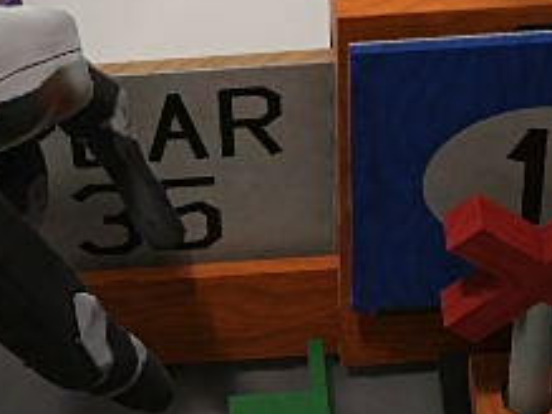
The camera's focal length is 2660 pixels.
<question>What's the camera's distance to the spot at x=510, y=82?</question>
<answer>70.5 cm</answer>
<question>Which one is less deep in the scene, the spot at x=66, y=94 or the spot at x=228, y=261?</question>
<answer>the spot at x=66, y=94</answer>
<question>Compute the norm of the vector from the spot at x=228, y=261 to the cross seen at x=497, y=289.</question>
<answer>9.4 cm</answer>
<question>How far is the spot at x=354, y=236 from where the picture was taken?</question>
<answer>75.5 cm</answer>
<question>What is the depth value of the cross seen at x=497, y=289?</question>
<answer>73.5 cm</answer>
